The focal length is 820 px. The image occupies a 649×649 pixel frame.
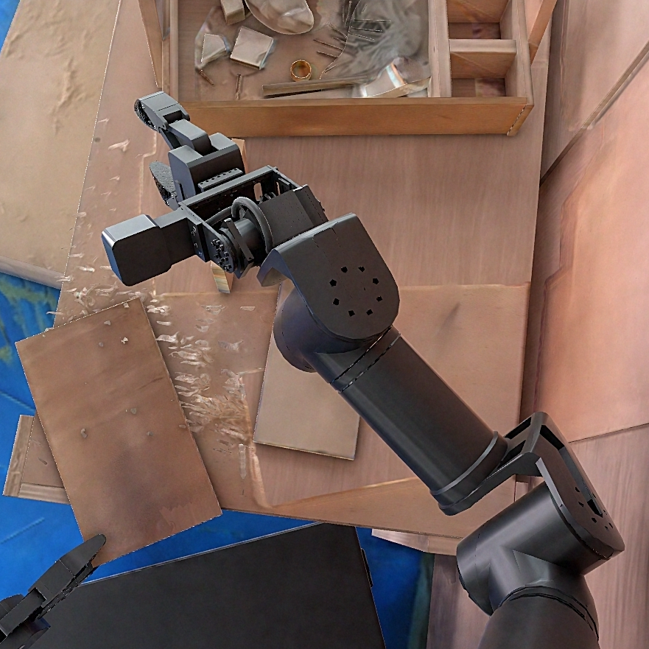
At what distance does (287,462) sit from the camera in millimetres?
1031

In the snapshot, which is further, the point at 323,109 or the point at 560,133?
the point at 560,133

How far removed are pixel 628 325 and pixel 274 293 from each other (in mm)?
454

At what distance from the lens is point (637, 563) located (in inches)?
28.30

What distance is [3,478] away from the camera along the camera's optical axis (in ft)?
5.55

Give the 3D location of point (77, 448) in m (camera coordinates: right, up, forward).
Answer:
(-0.301, -0.152, 1.008)

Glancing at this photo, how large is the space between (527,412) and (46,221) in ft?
3.33

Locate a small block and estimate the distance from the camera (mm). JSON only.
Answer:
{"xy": [231, 2], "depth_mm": 1126}

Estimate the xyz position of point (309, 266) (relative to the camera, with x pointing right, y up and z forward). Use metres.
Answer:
(-0.012, 0.045, 0.637)

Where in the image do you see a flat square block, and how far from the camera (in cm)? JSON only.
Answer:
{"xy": [249, 48], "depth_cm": 113.2}

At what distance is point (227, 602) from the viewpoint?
1.38 meters

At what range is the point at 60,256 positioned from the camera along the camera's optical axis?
5.293 feet

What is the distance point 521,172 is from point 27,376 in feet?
2.30

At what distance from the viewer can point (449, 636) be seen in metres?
1.45

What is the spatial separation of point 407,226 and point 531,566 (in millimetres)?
578

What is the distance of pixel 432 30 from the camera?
1106 millimetres

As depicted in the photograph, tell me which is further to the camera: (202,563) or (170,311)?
(202,563)

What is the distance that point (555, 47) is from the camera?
124.7 centimetres
